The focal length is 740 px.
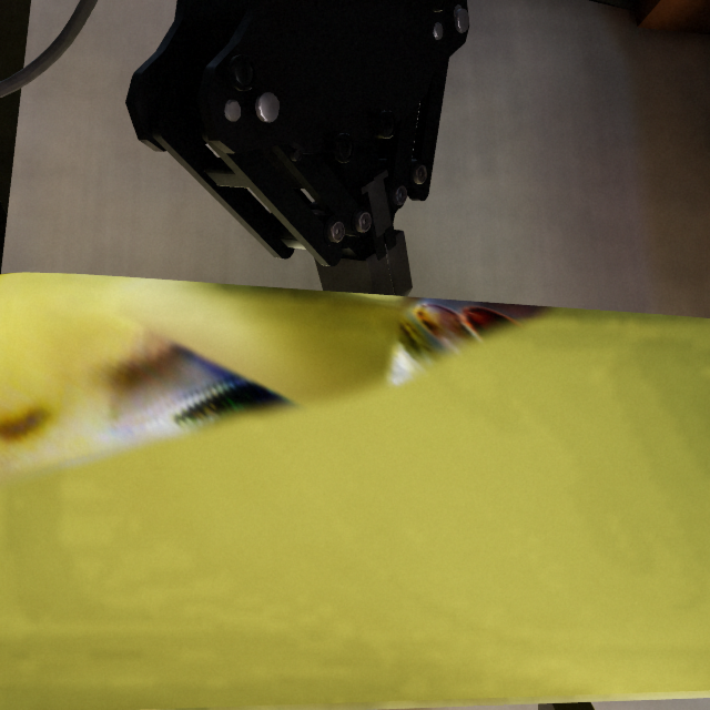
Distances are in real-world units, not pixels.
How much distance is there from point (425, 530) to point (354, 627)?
2.3cm

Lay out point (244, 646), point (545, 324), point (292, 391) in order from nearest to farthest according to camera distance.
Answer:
point (244, 646) → point (292, 391) → point (545, 324)

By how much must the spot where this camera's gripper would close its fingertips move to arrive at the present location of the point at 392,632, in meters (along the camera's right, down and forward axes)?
(0.000, -0.030, -0.037)

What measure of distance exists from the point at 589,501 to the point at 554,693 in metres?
0.038

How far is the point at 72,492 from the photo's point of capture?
13.5 centimetres

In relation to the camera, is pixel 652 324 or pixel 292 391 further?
pixel 652 324

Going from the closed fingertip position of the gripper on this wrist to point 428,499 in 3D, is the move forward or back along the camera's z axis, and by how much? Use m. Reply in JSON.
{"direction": "back", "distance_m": 0.024}

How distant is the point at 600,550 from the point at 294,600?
6.2cm

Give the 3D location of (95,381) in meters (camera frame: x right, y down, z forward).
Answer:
(-0.051, 0.005, 0.145)

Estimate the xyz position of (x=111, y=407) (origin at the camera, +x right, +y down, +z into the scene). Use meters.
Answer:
(-0.047, 0.010, 0.143)

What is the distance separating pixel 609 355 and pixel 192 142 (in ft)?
0.342

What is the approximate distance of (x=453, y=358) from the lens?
16.3 centimetres

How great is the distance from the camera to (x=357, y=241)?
182 mm

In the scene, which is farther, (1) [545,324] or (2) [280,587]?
(1) [545,324]

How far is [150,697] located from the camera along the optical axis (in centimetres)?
12.4

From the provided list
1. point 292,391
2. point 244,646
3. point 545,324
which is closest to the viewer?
point 244,646

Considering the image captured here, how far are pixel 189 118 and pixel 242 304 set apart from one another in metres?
0.040

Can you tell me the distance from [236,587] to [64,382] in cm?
5.2

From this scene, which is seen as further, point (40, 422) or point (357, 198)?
point (357, 198)

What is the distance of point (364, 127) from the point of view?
6.53 inches

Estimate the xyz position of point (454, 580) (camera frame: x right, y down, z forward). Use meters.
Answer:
(0.019, 0.043, 0.140)

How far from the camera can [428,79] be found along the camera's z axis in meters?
0.181

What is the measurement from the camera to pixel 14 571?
5.00 inches

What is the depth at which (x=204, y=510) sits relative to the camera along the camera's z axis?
0.137 m

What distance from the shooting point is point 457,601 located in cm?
13.8

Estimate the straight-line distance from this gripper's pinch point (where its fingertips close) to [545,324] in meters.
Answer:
0.095

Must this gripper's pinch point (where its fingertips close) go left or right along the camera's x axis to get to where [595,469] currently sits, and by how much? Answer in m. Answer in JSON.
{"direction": "right", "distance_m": 0.044}
